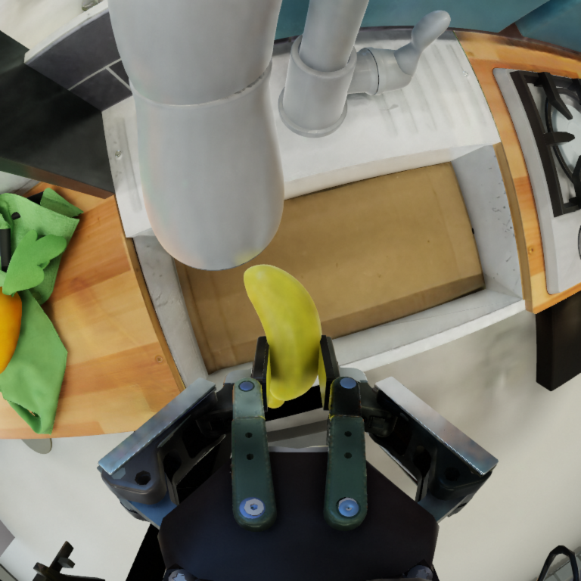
Prompt: What distance separates the yellow banana located at (x=295, y=377) from the camera? Use mm.
Response: 151 mm.

Prompt: Depth check: is the spot at pixel (x=349, y=255) in front of the orange carrot located at (x=29, y=276) from the camera's point of view?
Response: No.

Prompt: depth from camera for the grey tap located at (x=391, y=68)
Use mm.
Response: 135 mm.

Prompt: Find the depth of the spot at pixel (x=77, y=293). Use mm.
Response: 213 mm.

Prompt: Tell me how far into the scene the spot at pixel (x=23, y=79) sits, measured from the camera. Use mm.
Response: 93 mm.

Prompt: Give the depth of the spot at pixel (x=236, y=489) relative to the camera. Use mm.
Response: 72 mm.

Prompt: Compute the depth of the spot at pixel (x=414, y=125) in camera coordinates. Use mm.
Response: 196 mm.

Prompt: Can you tell me which is farther away, the spot at pixel (x=559, y=223) or the spot at pixel (x=498, y=380)?
Response: The spot at pixel (x=498, y=380).

